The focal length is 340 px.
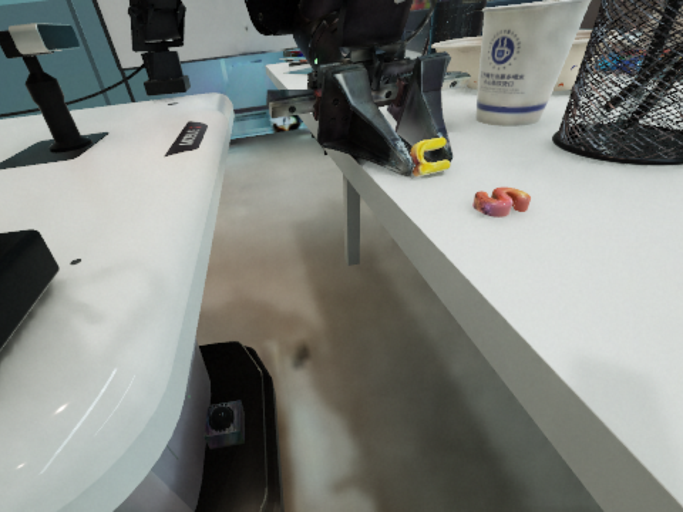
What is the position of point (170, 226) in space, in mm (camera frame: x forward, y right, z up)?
(184, -101, 17)

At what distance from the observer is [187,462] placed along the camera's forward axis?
547 mm

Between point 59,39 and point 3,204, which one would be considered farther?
point 59,39

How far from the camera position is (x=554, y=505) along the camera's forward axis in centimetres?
73.3

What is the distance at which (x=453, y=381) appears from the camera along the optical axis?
0.960m

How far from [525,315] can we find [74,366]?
0.503ft

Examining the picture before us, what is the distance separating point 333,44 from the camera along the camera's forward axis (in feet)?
0.861

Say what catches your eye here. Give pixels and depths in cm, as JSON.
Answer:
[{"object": "white paper cup", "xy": [517, 73], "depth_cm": 28.6}, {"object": "orange letter", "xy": [510, 196], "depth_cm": 19.0}, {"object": "yellow letter", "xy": [421, 169], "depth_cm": 22.2}]

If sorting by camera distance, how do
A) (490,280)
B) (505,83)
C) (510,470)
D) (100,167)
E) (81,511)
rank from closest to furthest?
(81,511) → (490,280) → (100,167) → (505,83) → (510,470)

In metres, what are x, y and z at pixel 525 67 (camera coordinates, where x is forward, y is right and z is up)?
(0.282, 0.139, 0.146)

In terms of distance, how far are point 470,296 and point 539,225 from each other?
6.2 cm

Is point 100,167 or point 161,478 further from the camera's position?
point 161,478

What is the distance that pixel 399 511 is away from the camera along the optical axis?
70.8cm

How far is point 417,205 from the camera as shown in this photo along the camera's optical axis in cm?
19.6

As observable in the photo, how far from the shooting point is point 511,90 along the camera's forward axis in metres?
0.295

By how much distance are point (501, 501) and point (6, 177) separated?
0.961 m

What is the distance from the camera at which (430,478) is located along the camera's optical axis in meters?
0.761

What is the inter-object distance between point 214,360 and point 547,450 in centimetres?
80.3
